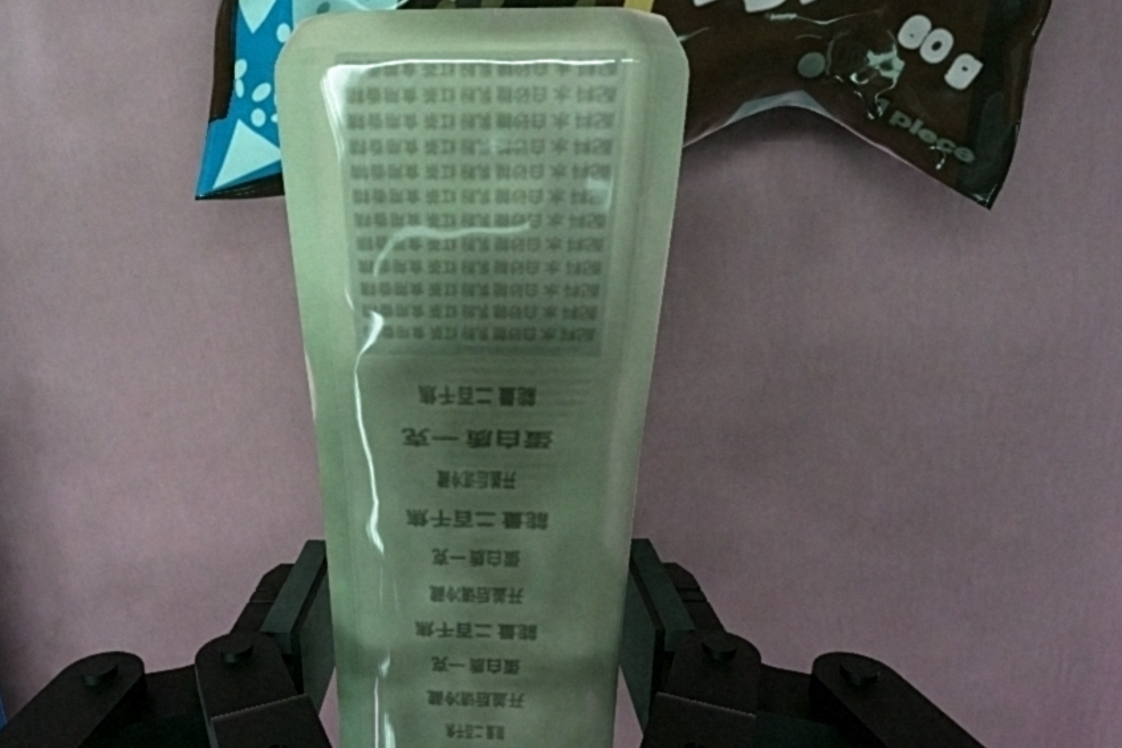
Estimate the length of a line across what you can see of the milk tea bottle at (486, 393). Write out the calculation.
Actual size ~ 5.0 cm
Endpoints: (311, 404), (649, 384)
Size in pixels = sqrt((649 - 311)**2 + (404 - 384)**2) = 339 px
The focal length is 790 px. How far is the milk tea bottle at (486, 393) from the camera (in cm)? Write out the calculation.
Distance from the camera = focal length * actual size / size in pixels = 790 * 5.0 / 339 = 11.7 cm
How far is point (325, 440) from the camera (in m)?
0.121
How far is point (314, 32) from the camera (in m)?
0.100
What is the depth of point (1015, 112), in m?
0.173
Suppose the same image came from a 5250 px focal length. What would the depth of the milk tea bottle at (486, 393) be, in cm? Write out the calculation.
Distance from the camera = focal length * actual size / size in pixels = 5250 * 5.0 / 339 = 77.4 cm
